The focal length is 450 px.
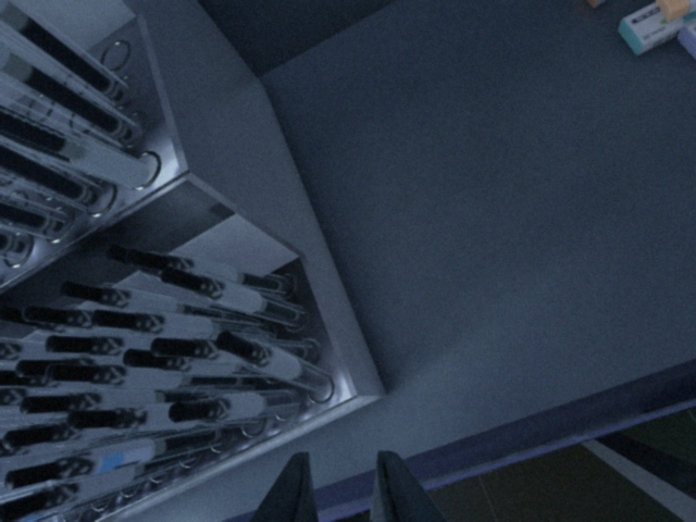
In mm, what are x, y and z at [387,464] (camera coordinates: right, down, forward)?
(7, 38, 84)

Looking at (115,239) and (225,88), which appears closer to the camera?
(115,239)

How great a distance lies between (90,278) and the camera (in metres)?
0.183

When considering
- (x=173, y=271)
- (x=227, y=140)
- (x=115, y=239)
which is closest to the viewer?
(x=173, y=271)

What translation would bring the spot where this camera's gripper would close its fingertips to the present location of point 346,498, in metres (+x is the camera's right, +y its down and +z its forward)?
(0.001, 0.090, 0.164)

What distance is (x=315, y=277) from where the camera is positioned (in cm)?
23.3

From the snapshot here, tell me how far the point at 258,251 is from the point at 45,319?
89 millimetres

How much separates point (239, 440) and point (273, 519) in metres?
0.168

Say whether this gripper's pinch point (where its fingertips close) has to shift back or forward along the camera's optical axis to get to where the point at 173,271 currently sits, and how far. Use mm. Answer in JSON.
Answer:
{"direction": "forward", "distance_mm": 47}

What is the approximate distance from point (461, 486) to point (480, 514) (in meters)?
0.087

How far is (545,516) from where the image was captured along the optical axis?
1270 millimetres

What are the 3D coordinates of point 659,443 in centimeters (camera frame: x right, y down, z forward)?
(85.2, 49.8, 123.1)

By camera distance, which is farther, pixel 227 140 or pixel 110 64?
pixel 227 140

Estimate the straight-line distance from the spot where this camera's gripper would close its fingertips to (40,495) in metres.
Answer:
0.118

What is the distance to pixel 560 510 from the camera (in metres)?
1.262

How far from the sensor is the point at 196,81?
0.651 feet

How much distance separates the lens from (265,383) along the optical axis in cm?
22.3

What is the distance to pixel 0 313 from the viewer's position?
0.511 feet

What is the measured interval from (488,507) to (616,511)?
33.2cm

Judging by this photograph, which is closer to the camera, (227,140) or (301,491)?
(301,491)

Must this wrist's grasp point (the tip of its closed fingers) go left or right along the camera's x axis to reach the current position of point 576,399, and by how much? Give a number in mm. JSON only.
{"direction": "right", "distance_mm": 120}

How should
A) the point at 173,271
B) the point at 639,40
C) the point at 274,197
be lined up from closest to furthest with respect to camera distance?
the point at 173,271
the point at 274,197
the point at 639,40

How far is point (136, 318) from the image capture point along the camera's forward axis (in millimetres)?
155

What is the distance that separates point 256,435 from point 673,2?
0.315 metres

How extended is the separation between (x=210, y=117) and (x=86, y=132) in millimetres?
48

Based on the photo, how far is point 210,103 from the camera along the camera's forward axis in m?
0.202

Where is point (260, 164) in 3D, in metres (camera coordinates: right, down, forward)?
(-0.045, -0.050, 0.234)
